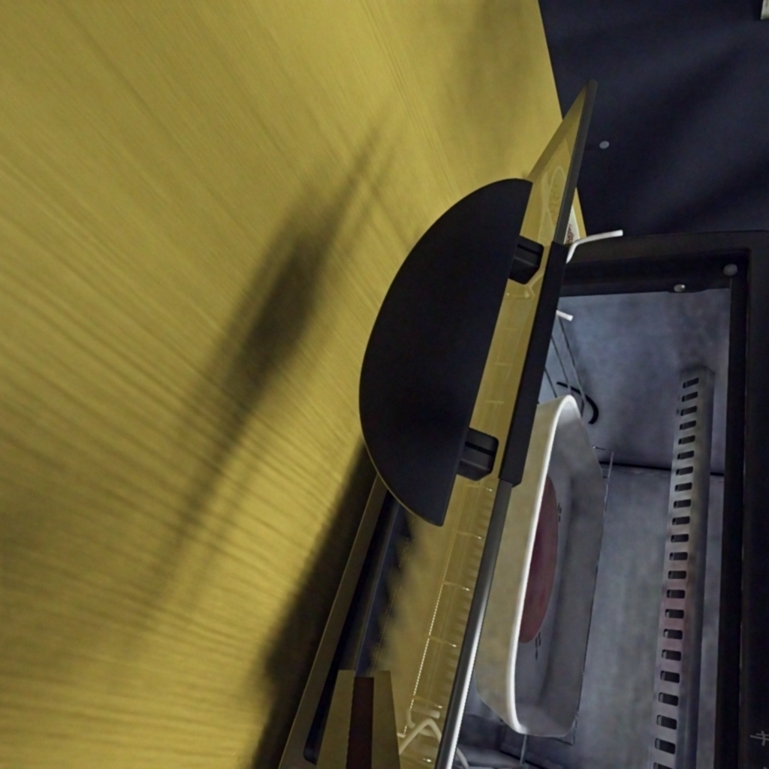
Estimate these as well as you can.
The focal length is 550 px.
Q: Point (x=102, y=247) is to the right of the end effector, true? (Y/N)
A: N
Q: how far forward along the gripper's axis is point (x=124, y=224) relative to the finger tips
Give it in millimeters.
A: 61 mm
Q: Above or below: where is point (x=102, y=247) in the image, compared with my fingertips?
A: above
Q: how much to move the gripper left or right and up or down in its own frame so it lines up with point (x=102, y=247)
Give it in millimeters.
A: left: 86 mm; up: 117 mm
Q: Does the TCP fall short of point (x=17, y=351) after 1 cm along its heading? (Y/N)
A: Y
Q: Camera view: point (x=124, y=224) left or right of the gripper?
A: left
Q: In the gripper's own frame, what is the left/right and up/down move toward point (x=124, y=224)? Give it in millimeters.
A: left: 82 mm; up: 125 mm
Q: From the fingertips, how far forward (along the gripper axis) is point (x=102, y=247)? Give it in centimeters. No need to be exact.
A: 5 cm
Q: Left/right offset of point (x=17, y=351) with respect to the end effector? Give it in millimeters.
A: left: 100 mm
